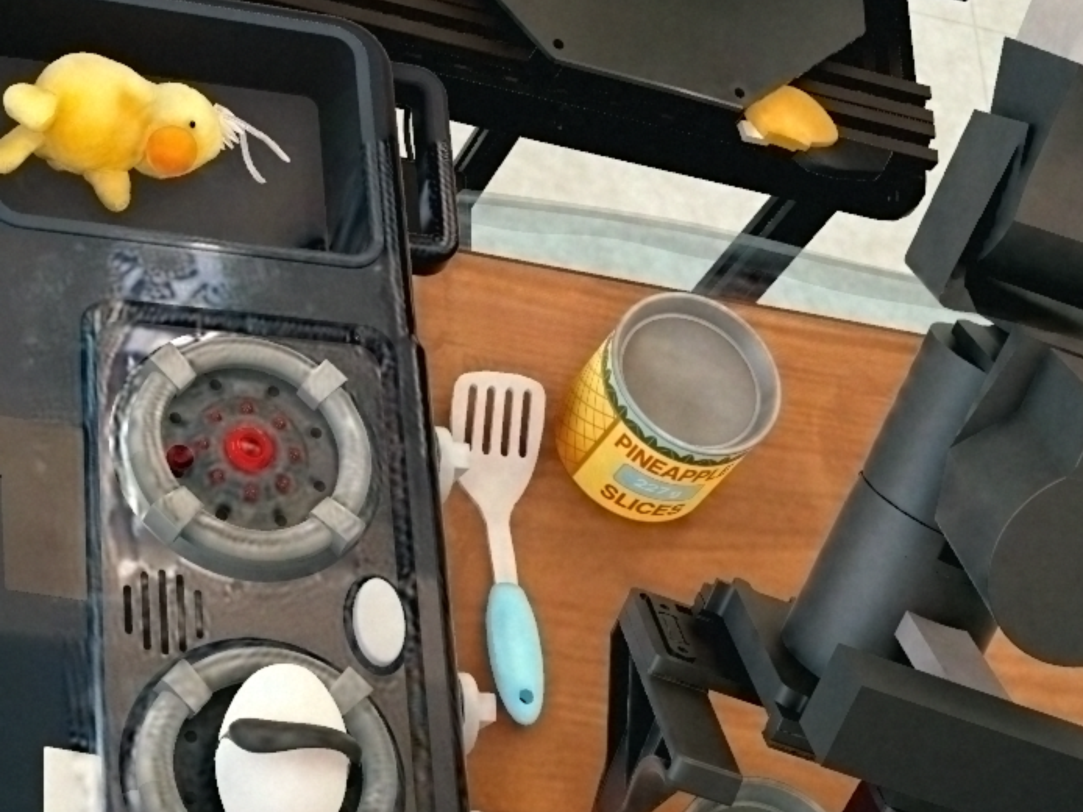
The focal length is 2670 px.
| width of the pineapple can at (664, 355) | 85 mm |
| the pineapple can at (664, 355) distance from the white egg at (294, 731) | 237 mm |
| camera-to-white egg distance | 767 mm |
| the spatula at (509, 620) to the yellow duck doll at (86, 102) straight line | 225 mm |
